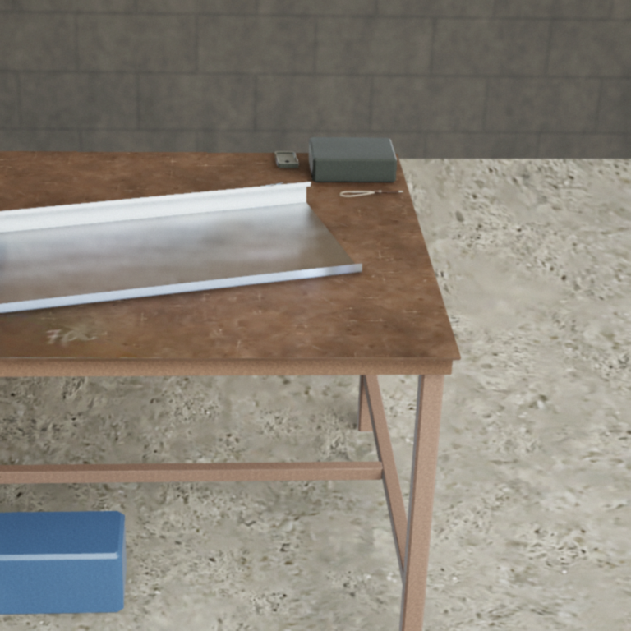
The camera's distance to the silver metal panel seen at (276, 232) comes out to 9.8 ft.
The camera depth at the grey case seen at (333, 151) is 10.6 ft.
The Euclidean distance from the surface at (401, 285) to the silver metal panel seen at (276, 232) measures 1.0 ft.
The surface at (431, 568) lies at roughly 10.5 ft from the camera.
The camera's distance to the surface at (401, 285) comes out to 9.2 ft.
Looking through the camera, the surface at (125, 246) is about 9.5 ft away.
